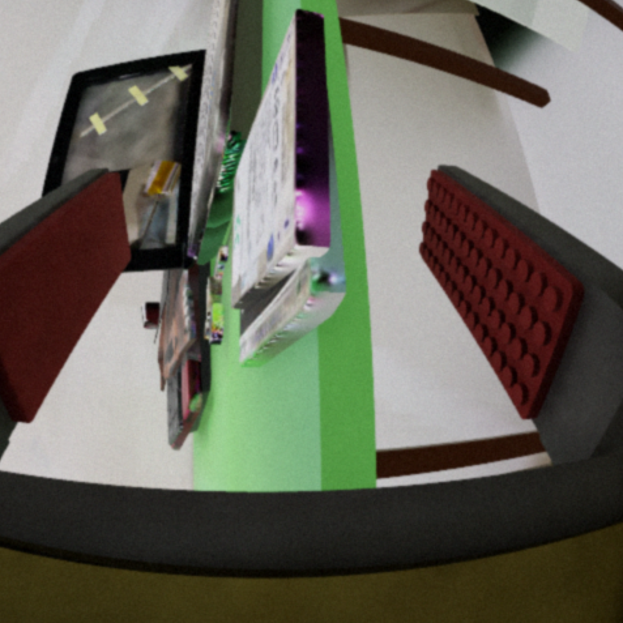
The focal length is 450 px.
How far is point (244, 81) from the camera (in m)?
0.211
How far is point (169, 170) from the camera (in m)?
0.404
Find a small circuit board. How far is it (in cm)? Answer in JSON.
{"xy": [218, 311], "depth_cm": 30.7}
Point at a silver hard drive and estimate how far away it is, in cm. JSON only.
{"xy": [269, 264], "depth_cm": 11.6}
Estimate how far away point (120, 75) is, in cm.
44.9
